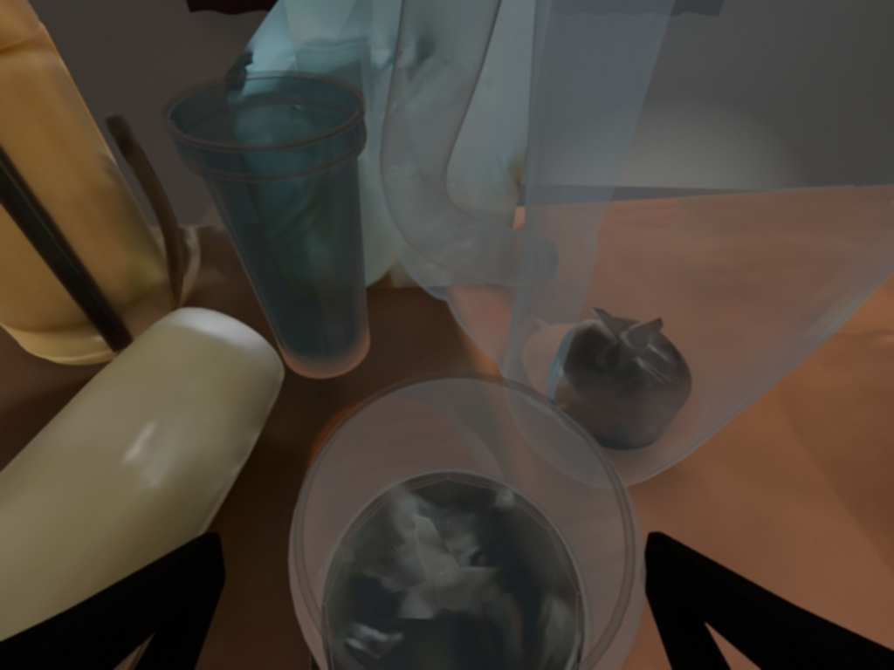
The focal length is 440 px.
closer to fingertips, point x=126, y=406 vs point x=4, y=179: Point x=126, y=406.
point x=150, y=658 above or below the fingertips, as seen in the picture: Below.
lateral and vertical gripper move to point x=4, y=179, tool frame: 16.4 cm left and 8.7 cm up.
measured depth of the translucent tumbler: 16.9 cm.
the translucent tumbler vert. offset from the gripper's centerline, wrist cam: 6.9 cm up.
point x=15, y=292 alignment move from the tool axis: 19.0 cm left and 3.9 cm up.
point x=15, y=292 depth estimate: 20.0 cm.
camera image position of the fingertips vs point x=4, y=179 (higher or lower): Lower.
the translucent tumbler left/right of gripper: Left.
